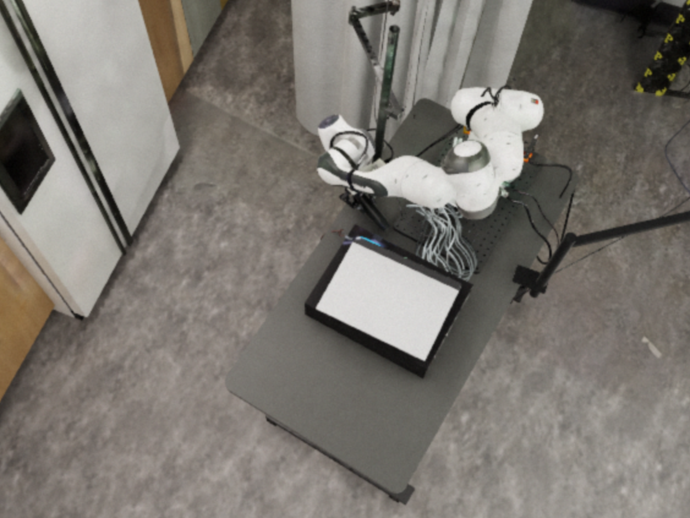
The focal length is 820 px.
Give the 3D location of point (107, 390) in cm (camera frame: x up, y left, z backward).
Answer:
(-52.0, 94.4, -323.7)

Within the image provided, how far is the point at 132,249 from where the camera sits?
3.487m

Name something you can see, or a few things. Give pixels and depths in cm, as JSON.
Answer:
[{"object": "laptop", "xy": [415, 295], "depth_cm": 235.3}, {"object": "grey-green door", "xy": [202, 17], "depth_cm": 368.1}]

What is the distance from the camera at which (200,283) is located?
135.11 inches

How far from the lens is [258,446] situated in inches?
124.61

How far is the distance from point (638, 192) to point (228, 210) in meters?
1.809

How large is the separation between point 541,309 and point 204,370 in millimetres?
1405

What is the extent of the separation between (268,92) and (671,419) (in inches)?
87.96

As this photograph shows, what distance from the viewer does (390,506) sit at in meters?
3.089

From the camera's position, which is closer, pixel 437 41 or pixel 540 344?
pixel 437 41

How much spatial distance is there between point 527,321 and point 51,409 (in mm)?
1945

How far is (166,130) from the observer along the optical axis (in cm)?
337.7

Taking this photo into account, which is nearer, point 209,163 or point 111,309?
point 111,309

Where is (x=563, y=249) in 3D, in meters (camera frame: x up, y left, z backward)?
(0.027, -0.600, -2.273)

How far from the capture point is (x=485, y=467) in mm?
3159

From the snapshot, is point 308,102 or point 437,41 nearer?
point 437,41

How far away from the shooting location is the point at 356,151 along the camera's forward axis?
7.539 feet

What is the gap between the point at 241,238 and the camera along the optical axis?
11.554 ft
